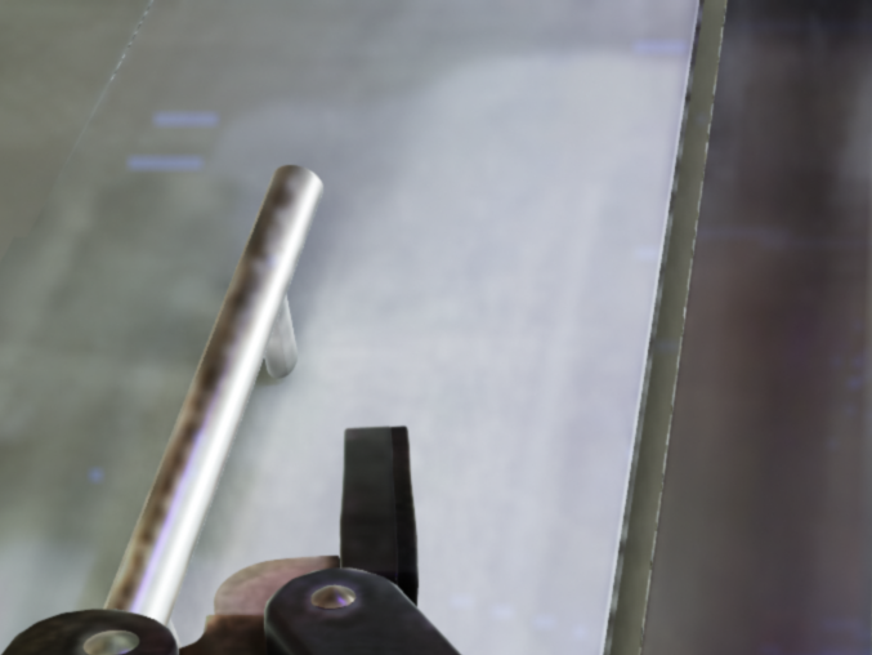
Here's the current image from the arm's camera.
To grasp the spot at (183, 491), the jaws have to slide left.
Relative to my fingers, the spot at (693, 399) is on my right.
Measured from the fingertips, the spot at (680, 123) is 7 inches away.
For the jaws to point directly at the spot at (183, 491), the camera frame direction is down.
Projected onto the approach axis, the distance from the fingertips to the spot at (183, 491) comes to 3 inches.
